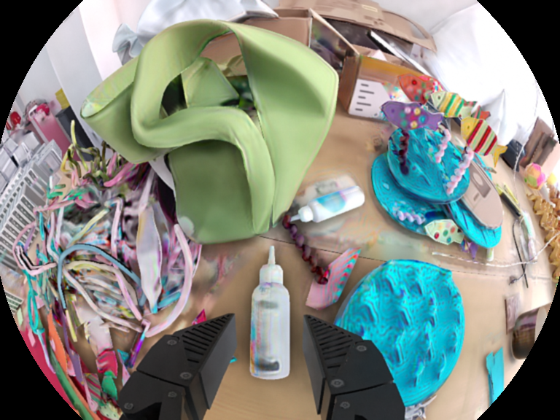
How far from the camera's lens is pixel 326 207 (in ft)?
0.63

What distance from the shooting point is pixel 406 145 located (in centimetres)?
19.5

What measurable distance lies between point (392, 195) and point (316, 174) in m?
0.10

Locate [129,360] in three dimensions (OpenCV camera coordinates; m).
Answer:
(-0.147, 0.147, 0.113)

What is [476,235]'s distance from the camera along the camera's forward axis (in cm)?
16.5

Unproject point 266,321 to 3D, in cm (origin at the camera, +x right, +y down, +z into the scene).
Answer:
(-1.0, 8.1, 12.9)

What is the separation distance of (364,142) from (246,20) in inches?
10.50

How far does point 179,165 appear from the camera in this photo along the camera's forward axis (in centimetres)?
13.1

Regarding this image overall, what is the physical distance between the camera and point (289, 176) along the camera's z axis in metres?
0.15

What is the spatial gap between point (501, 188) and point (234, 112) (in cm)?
52.7

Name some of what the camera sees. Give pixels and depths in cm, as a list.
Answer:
- dark twisted pipe cleaner (285,223): 18.6 cm
- white glue bottle (273,321): 13.0 cm

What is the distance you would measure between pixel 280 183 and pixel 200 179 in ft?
0.20

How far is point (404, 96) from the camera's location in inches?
11.06

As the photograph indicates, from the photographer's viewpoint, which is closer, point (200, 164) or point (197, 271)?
point (200, 164)

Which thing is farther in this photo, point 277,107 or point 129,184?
point 129,184

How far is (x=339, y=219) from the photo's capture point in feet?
0.69

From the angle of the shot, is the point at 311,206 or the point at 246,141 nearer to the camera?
the point at 246,141

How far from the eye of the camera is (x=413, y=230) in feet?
0.65
